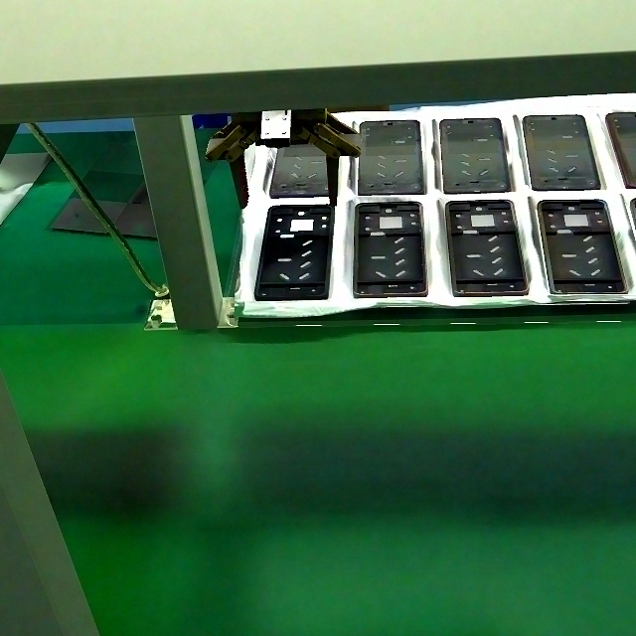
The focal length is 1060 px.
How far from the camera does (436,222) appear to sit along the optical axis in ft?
3.685

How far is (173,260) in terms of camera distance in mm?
999

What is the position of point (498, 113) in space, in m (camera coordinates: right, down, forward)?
(0.220, -0.249, 1.292)

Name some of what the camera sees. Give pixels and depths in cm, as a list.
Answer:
- grey metal post (182,186): 94.5 cm

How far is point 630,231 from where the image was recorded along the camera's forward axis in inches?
42.77

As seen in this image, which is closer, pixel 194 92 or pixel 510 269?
pixel 194 92

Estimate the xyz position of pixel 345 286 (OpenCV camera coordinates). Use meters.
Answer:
(0.027, -0.031, 1.050)

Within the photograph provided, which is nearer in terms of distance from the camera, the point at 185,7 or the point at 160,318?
the point at 185,7

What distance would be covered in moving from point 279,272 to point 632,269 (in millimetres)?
351

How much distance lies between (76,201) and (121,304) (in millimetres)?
209

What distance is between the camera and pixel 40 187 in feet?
4.195

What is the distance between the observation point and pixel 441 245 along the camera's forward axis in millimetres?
1090

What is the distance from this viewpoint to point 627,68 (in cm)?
44.4

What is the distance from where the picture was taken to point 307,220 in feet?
3.809

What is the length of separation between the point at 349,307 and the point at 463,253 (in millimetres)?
149

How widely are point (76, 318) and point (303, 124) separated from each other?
0.304 m

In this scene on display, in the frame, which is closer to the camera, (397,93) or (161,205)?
(397,93)

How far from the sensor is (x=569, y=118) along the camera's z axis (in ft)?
4.184
